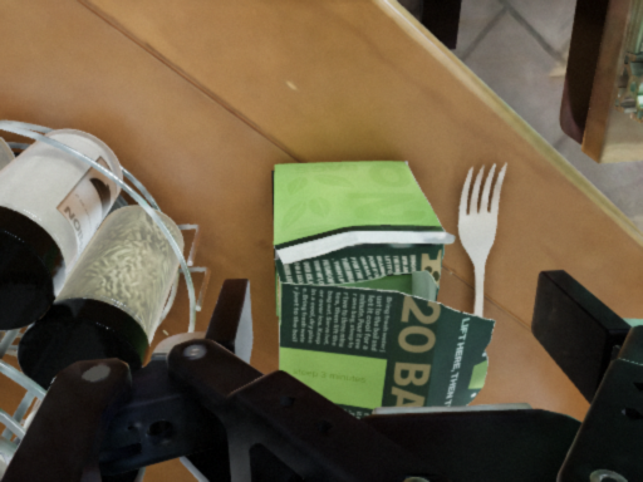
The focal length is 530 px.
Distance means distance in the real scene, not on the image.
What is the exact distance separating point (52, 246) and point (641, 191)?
1.414m

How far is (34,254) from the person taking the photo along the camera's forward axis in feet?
0.560

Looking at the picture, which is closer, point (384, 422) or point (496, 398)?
point (384, 422)

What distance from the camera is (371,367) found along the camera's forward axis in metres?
0.225

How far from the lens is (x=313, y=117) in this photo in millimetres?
262

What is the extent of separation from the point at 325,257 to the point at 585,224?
177mm

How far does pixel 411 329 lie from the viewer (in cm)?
21.3

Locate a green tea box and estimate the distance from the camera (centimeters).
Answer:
(367, 227), 19.9 centimeters

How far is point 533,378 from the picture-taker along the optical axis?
0.357 metres

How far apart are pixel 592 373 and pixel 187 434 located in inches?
3.78

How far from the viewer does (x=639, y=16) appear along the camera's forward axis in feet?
1.086

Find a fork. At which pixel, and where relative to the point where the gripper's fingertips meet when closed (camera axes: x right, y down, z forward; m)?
[481,236], offset (0.069, -0.017, 0.126)

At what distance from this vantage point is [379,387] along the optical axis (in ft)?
0.753

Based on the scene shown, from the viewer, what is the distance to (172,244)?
0.782 feet

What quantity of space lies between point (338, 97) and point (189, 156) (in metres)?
0.081

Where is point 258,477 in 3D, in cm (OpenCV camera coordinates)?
(-1.1, 4.2, 9.4)

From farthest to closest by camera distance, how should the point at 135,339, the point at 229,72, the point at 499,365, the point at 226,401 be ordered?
the point at 499,365 → the point at 229,72 → the point at 135,339 → the point at 226,401

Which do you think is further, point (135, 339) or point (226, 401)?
point (135, 339)

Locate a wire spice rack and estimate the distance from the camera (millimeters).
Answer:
(9, 126), 209 millimeters

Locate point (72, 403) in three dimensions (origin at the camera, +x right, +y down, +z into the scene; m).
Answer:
(-0.045, 0.029, 0.095)
